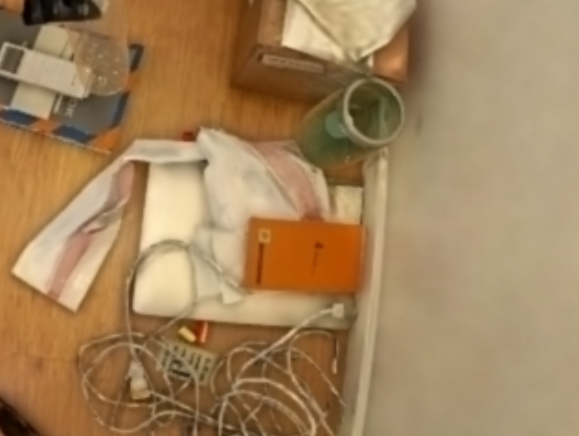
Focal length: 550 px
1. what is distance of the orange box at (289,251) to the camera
746 mm
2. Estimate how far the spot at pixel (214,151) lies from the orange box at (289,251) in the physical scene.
167 mm
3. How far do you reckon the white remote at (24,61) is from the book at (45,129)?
96 mm
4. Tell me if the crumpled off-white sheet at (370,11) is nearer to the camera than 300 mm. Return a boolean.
False
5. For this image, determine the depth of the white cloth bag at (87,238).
687 mm
